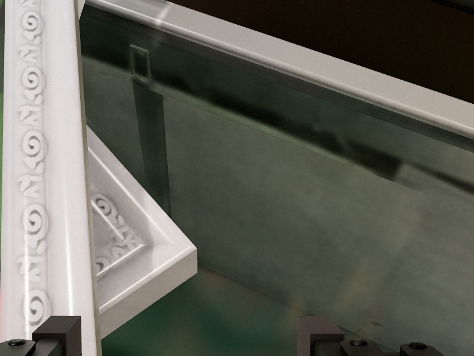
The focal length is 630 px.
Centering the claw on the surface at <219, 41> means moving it 1.3 centimeters to the right and 11.0 centimeters up.
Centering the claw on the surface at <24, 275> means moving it 5.1 centimeters to the left and 1.1 centimeters up.
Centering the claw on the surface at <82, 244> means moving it 3.4 centimeters to the left and 2.0 centimeters up.
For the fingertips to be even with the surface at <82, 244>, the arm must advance 5.5 centimeters.
